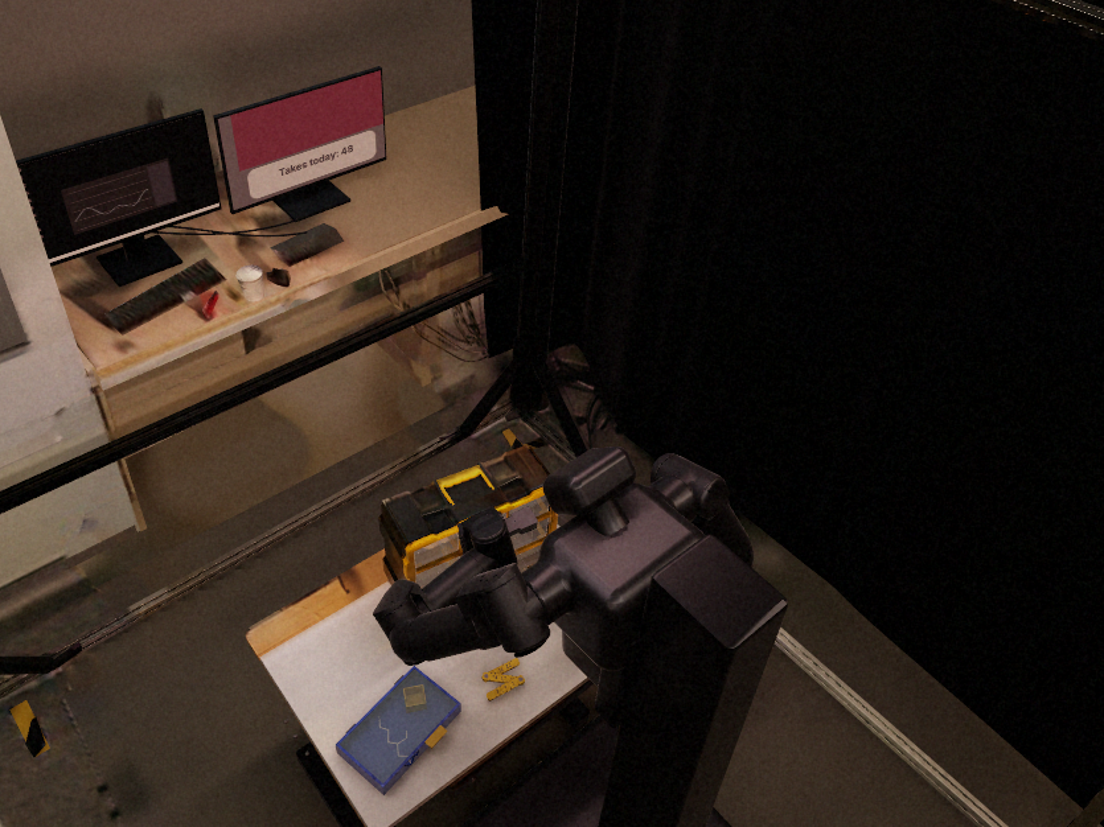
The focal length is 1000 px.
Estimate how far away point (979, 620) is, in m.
2.830
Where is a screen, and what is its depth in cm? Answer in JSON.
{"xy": [136, 167], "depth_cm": 299.8}
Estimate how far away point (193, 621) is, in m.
3.090
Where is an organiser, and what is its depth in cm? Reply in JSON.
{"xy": [378, 745], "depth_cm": 215.9}
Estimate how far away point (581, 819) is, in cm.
248.6
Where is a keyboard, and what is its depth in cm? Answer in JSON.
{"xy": [200, 272], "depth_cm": 316.4}
